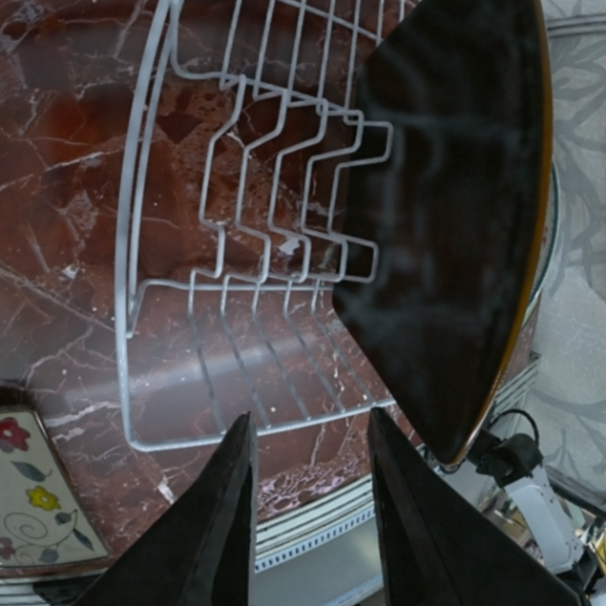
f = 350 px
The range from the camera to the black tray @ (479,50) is 0.100m.
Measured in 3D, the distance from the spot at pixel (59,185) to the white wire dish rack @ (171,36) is 0.124m.
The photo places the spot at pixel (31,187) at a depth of 0.172m.
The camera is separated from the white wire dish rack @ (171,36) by 0.128m.
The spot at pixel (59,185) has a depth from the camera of 0.182m.
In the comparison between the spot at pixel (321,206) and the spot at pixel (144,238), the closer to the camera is the spot at pixel (144,238).
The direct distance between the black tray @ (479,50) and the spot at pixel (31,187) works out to 0.265m.
